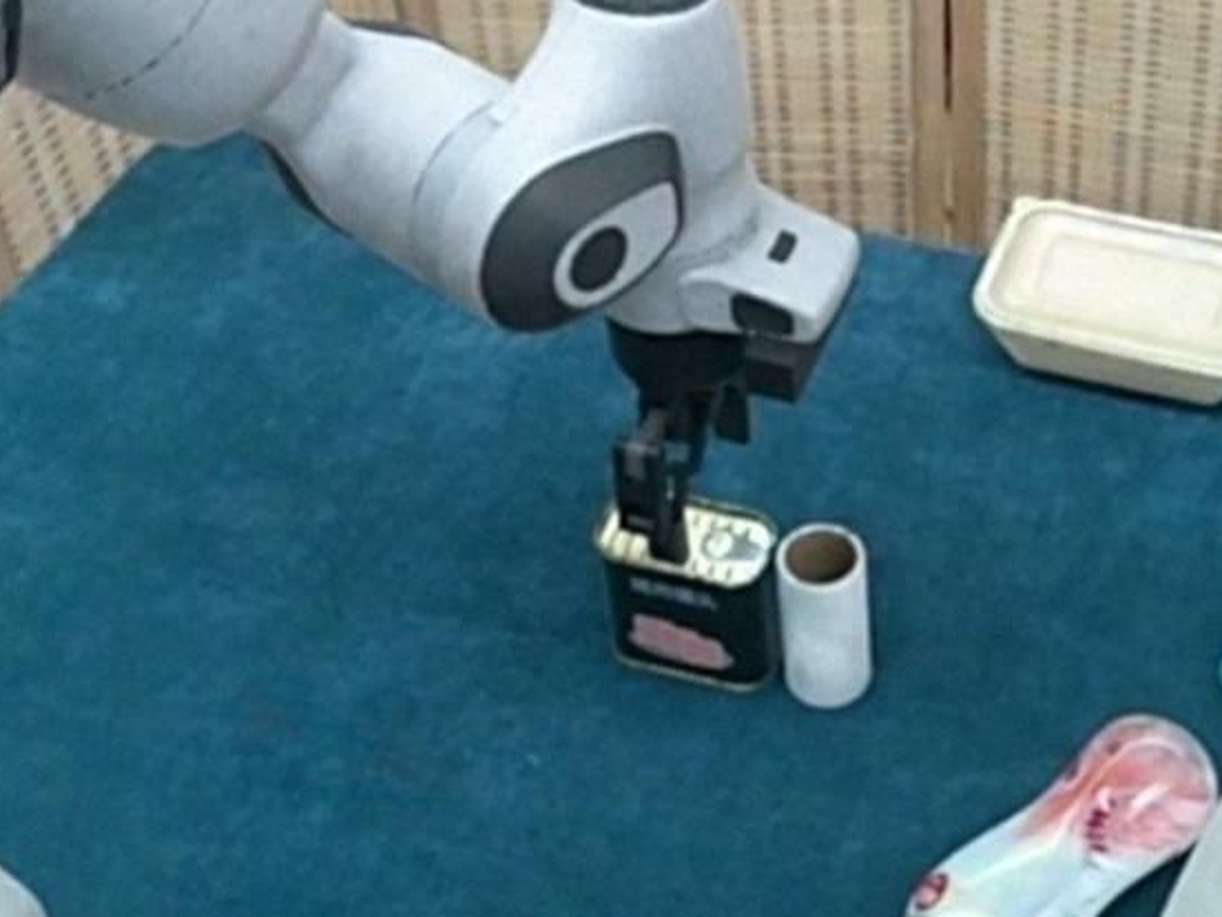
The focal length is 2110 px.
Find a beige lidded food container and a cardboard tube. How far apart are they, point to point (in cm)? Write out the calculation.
Beige lidded food container: at (1174, 382), depth ≈ 130.8 cm
Cardboard tube: at (809, 608), depth ≈ 112.0 cm
Gap across the image ≈ 25.9 cm
Depth gap = 130.8 - 112.0 = 18.8 cm
Distance = √(gap across the image² + depth gap²) = √(25.9² + 18.8²) = 32.0 cm
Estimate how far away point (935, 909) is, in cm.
99.8
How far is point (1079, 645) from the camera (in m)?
1.19
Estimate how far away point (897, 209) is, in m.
1.97
